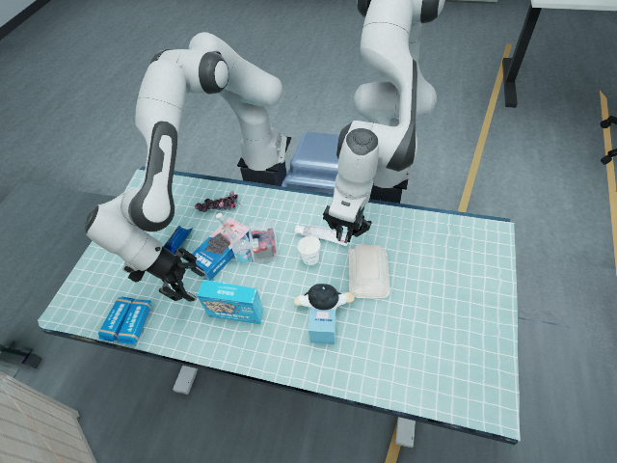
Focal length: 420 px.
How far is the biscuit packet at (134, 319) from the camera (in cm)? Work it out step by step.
Real size ≈ 13.5 cm
Edge pixels: (125, 343), (143, 299)
Apparent size = √((143 - 125)² + (343 - 299)²) = 48 px
Depth = focal length · real size / apparent size = 420 · 13.5 / 48 = 118.1 cm
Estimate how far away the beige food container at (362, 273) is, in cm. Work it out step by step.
Real size ≈ 16.3 cm
Edge pixels: (369, 245), (369, 296)
Apparent size = 296 - 245 = 51 px
Depth = focal length · real size / apparent size = 420 · 16.3 / 51 = 134.2 cm
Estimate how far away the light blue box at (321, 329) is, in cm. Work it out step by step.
Real size ≈ 9.8 cm
Edge pixels: (321, 343), (323, 310)
Apparent size = √((323 - 321)² + (343 - 310)²) = 33 px
Depth = focal length · real size / apparent size = 420 · 9.8 / 33 = 124.7 cm
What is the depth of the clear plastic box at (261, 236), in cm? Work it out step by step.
Real size ≈ 13.5 cm
Edge pixels: (259, 220), (265, 261)
Apparent size = √((265 - 259)² + (261 - 220)²) = 41 px
Depth = focal length · real size / apparent size = 420 · 13.5 / 41 = 138.3 cm
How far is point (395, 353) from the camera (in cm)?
117.6
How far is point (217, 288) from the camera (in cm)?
118.3
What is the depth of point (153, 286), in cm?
136.0
